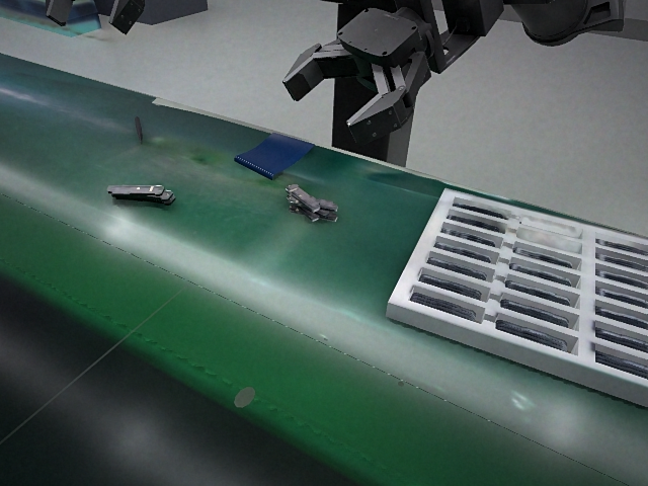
Tell me the distance between the camera and the white tray at (487, 251). I need it in cm. Format: JSON
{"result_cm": 57}
Given 50 cm, is the blue sheet at (284, 151) nearer the camera than that? Format: JSON
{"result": false}
the depth at point (343, 132) (cm)? Format: JSON
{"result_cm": 113}
I'd like the distance from the camera to the metal brackets at (136, 189). I need it in cm. Format: JSON
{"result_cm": 66}
So how far is point (468, 329) from the metal brackets at (136, 189) (cm)? Format: JSON
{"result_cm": 47}
Guess how far point (521, 225) is from the lens. I need it in cm. Format: JSON
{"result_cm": 62}
Checking: how far is point (345, 108) from my camera right now (cm)? Format: JSON
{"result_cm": 109}
Assess if point (646, 262) is at a larger distance from the camera than point (468, 329). Format: JSON
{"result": true}
